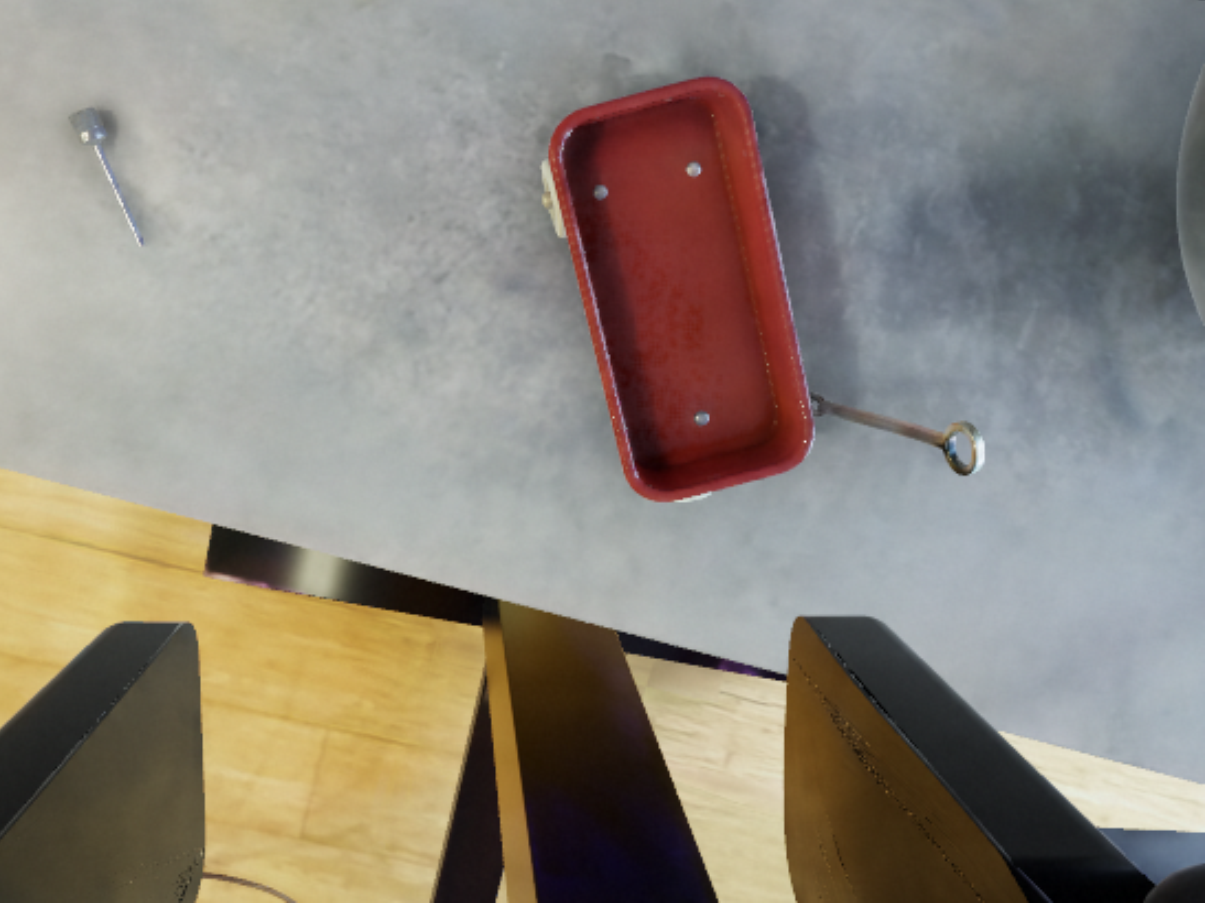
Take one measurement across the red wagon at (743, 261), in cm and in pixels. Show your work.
Physical size ≈ 9.8 cm
Opposite edges: (689, 79), (803, 459)
Size in the image = √((803 − 689)² + (459 − 79)²) = 397 px
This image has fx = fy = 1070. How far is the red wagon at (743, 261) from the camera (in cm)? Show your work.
Depth = focal length × physical size / size in the image = 1070 × 9.8 / 397 = 26.4 cm
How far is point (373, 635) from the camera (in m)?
1.123
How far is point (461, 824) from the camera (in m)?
1.028
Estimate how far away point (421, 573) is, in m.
0.318
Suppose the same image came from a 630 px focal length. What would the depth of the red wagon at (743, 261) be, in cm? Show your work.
Depth = focal length × physical size / size in the image = 630 × 9.8 / 397 = 15.6 cm
